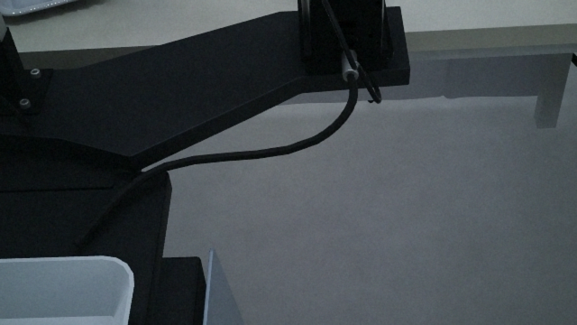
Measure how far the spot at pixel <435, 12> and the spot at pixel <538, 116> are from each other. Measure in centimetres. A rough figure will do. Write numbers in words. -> ninety-eight centimetres
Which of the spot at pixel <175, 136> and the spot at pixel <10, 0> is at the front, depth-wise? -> the spot at pixel <175, 136>
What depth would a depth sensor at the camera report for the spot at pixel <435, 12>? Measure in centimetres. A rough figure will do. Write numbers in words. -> seventy-nine centimetres
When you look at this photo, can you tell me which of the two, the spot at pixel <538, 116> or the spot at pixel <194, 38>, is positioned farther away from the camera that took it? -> the spot at pixel <538, 116>
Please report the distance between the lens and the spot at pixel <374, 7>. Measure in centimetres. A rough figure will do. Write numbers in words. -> sixty-four centimetres
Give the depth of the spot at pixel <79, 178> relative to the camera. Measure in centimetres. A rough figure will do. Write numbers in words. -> sixty-five centimetres
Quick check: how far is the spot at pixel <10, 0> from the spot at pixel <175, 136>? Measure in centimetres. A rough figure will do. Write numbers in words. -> thirty-four centimetres
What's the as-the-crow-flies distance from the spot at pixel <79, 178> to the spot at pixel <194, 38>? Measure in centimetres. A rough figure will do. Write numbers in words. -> eighteen centimetres
